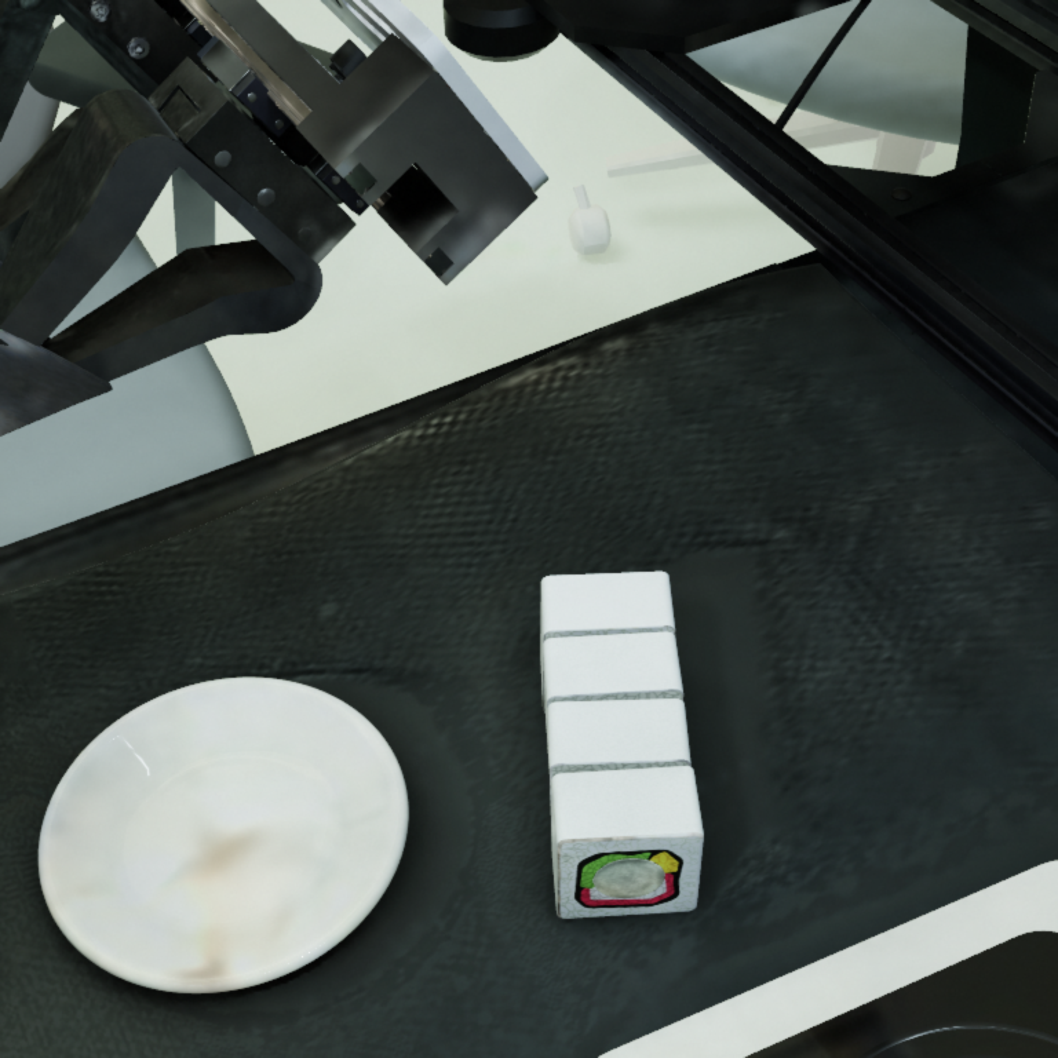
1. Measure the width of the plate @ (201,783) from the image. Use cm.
Approximately 10.0 cm
